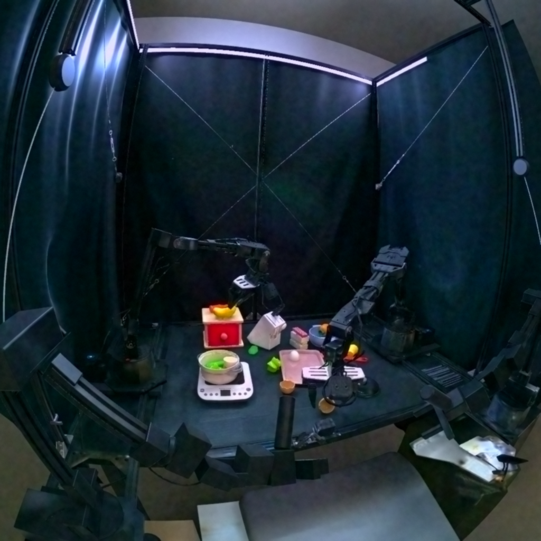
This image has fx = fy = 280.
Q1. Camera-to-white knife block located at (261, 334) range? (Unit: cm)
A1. 100.9 centimetres or so.

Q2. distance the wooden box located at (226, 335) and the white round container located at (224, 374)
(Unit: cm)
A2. Estimated: 29.6 centimetres.

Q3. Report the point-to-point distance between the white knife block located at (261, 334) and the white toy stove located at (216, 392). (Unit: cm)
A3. My estimate is 35.3 centimetres.

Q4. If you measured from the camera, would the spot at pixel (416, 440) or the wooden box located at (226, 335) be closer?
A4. Closer: the spot at pixel (416, 440)

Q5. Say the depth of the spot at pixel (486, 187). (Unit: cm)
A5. The depth is 69.9 centimetres.

